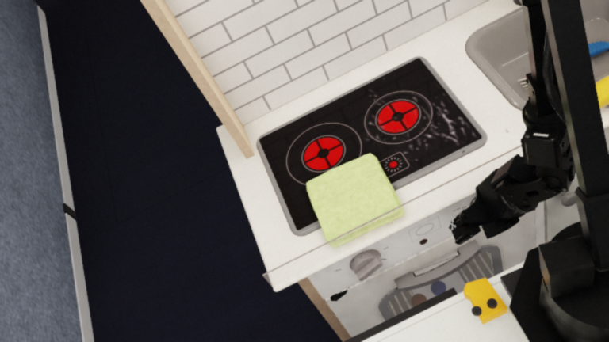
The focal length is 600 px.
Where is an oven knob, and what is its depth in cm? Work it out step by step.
Pixel: (371, 264)
Opposite edges: (354, 272), (379, 252)
Span in pixels = sqrt((379 - 354)**2 + (272 - 252)**2) = 32 px
Actual span ~ 4.2 cm
Distance from the camera = focal length * actual span / span in pixels = 600 * 4.2 / 32 = 78.8 cm
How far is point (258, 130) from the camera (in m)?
0.941
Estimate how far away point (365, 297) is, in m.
0.875
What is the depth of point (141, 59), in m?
2.064
